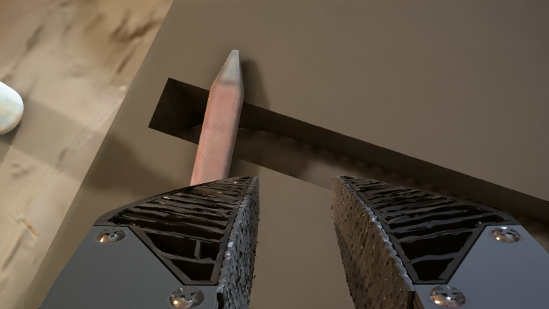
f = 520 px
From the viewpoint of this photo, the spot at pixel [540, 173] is 24.1 cm away.
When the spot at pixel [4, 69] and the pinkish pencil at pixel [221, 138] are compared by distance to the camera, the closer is the pinkish pencil at pixel [221, 138].
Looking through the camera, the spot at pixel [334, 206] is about 14.0 cm away.
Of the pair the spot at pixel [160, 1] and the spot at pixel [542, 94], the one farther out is the spot at pixel [160, 1].
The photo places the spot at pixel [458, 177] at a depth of 25.4 cm.
